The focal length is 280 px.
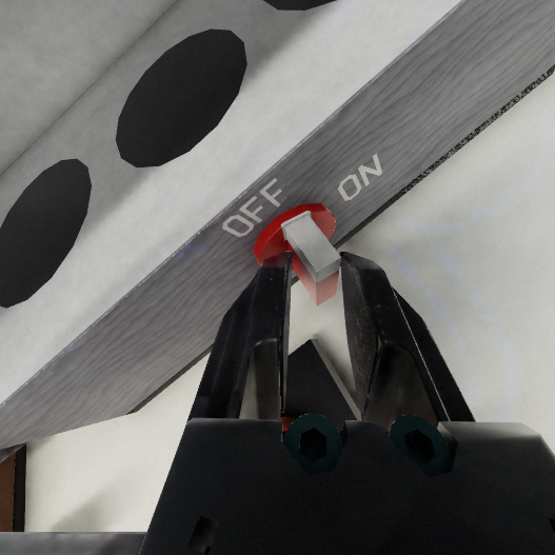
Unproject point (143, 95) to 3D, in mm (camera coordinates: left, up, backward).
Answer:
(60, 86, -121)

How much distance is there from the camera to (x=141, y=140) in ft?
0.371

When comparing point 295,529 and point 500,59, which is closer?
point 295,529

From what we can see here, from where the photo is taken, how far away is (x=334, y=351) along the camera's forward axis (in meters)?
0.142

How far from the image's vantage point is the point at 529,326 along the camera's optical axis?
104 millimetres

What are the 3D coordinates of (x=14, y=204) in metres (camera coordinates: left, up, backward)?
(0.133, 0.041, -0.154)

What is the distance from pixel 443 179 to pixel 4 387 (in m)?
0.199

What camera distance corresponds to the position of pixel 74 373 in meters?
0.121

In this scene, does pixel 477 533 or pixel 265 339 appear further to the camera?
pixel 265 339

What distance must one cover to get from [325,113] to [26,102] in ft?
0.554

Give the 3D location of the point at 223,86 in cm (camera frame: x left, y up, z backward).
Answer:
(2.0, 7.4, -9.5)

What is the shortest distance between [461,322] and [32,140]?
244 millimetres

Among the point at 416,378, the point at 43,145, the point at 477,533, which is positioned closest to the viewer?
the point at 477,533

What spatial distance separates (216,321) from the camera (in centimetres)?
14.6

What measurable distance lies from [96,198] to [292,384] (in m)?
0.118

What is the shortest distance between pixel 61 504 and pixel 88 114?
22.9 cm

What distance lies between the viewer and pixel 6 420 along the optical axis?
126mm

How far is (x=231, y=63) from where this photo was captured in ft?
0.316

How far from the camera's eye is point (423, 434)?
29 millimetres

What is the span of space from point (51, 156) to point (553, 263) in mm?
243

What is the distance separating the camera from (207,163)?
9.1 centimetres

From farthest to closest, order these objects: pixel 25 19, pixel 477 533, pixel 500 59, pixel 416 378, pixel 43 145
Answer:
pixel 43 145
pixel 25 19
pixel 500 59
pixel 416 378
pixel 477 533

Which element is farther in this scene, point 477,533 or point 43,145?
point 43,145
